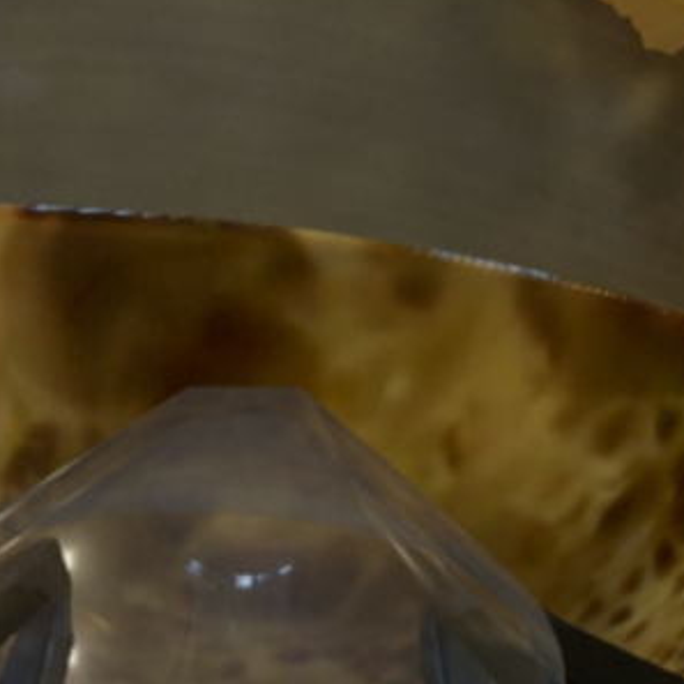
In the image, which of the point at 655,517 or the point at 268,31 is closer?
the point at 655,517

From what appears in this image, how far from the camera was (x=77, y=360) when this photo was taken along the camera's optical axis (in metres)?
0.15

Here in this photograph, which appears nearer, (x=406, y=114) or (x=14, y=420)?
(x=14, y=420)

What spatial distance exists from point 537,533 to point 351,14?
1.23 m

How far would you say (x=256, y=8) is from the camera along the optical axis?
1030 millimetres

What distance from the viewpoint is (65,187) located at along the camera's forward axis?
103.6cm

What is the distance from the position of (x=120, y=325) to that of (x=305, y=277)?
0.06m

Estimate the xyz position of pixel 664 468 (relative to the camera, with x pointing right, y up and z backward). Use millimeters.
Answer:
(146, -53, -194)

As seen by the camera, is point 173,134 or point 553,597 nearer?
point 553,597

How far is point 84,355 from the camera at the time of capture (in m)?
0.15

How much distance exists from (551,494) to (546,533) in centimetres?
1.8

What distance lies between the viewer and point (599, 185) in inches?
47.92

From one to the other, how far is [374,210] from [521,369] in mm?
1022

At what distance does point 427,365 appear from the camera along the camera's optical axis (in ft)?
0.56

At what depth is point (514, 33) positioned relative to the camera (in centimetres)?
112.1

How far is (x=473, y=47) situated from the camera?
1115 mm

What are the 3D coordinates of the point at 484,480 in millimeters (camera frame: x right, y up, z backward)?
(54, -50, -181)

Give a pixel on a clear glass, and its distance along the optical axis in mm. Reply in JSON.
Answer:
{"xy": [342, 659], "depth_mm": 88}
